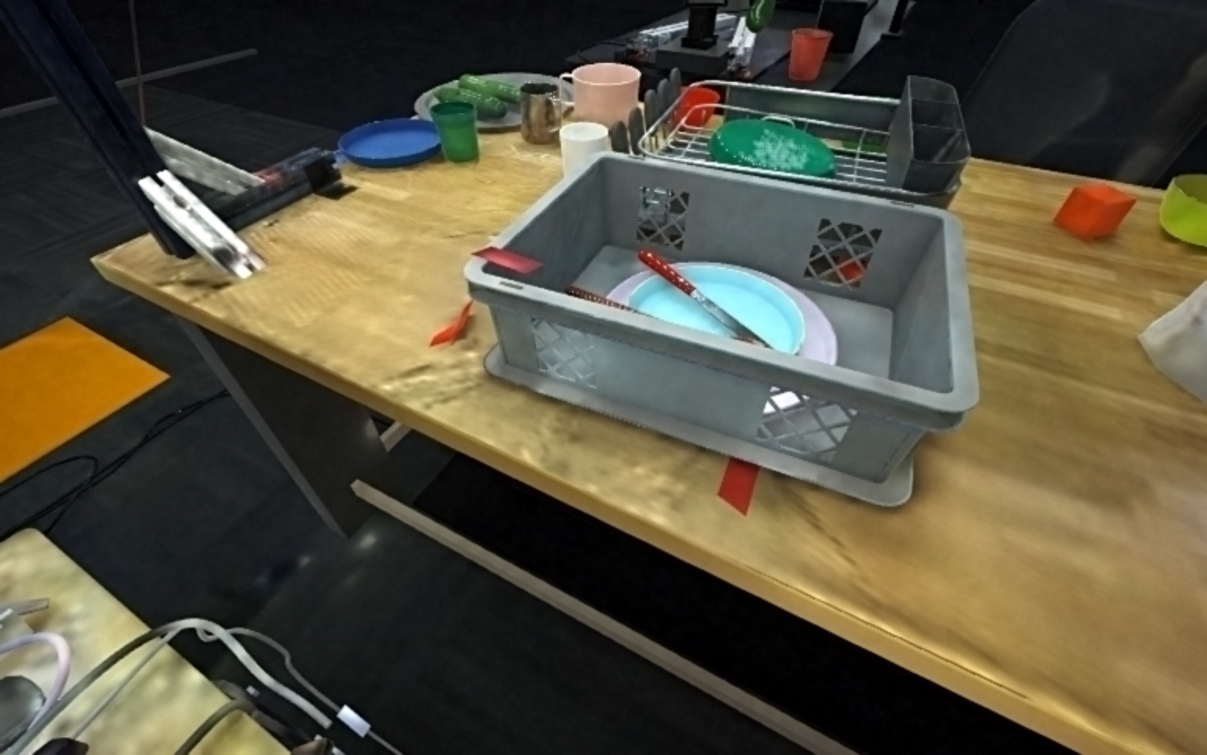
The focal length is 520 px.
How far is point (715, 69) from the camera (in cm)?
107.7
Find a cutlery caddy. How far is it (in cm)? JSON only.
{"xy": [926, 137], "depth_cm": 59.2}
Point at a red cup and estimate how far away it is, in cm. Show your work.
Location: (800, 58)
Endpoints: (808, 79), (813, 28)
Span in the image = √((813 − 808)² + (79 − 28)²) = 51 px
Physical span ≈ 10.7 cm
Depth = focal length × physical span ÷ span in the image = 520 × 10.7 ÷ 51 = 109.1 cm
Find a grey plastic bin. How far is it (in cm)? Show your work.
Location: (920, 370)
Endpoints: (511, 224), (977, 379)
Span in the image = √((977 − 511)² + (379 − 224)²) = 491 px
Physical span ≈ 39.9 cm
Depth = focal length × physical span ÷ span in the image = 520 × 39.9 ÷ 491 = 42.3 cm
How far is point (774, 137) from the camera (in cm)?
73.9
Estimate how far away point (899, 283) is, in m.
0.57
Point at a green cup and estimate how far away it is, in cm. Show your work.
Location: (458, 131)
Endpoints: (451, 101), (456, 161)
Span in the image = √((456 − 451)² + (161 − 101)²) = 60 px
Physical span ≈ 10.2 cm
Depth = focal length × physical span ÷ span in the image = 520 × 10.2 ÷ 60 = 88.4 cm
